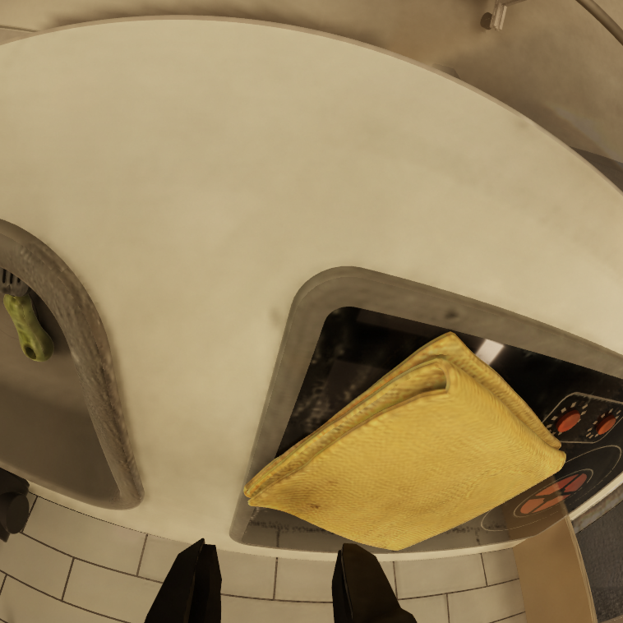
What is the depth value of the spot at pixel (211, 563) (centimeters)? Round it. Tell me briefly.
Around 7 centimetres.
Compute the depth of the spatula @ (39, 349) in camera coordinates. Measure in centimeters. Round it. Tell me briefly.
About 15 centimetres.
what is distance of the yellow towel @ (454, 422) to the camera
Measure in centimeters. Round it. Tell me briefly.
The camera is 8 centimetres from the yellow towel @ (454, 422).
